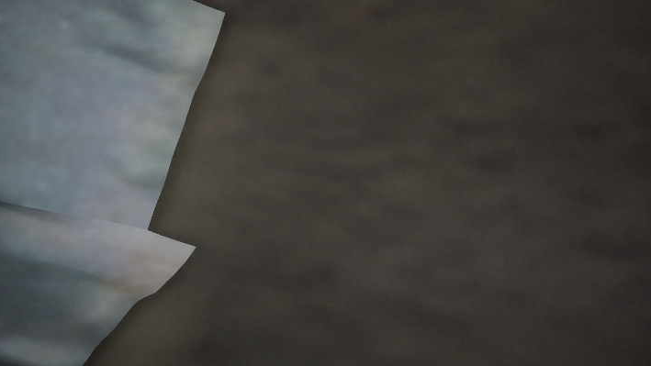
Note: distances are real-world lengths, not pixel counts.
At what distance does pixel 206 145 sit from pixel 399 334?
75 millimetres

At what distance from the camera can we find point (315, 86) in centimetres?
63.6

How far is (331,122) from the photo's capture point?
2.050 feet

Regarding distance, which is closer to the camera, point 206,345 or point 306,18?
point 206,345

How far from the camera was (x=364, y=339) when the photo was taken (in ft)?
1.838

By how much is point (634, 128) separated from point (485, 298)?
8.0 cm

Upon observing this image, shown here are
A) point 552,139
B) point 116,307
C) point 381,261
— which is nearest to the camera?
point 116,307

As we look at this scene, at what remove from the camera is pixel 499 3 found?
0.677 m

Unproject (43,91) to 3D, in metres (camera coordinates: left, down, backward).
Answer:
(0.061, -0.020, -0.601)

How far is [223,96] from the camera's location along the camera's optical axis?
62.8 centimetres

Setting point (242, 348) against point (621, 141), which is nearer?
point (242, 348)

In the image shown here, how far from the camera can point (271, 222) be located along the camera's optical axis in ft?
1.936

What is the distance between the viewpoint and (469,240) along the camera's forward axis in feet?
1.945

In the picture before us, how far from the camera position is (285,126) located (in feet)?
2.039

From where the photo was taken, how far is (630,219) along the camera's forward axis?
1.989 feet

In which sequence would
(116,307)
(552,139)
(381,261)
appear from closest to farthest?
(116,307), (381,261), (552,139)

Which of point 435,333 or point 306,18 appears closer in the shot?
point 435,333

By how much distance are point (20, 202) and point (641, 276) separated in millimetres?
132

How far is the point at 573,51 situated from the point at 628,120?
0.099 ft

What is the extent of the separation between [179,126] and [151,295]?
50 mm

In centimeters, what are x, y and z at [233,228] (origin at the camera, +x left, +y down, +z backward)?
(1.9, 1.0, -58.7)

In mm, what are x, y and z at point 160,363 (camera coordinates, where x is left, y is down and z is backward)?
(33, 36, -546)

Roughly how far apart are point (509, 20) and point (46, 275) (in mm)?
164
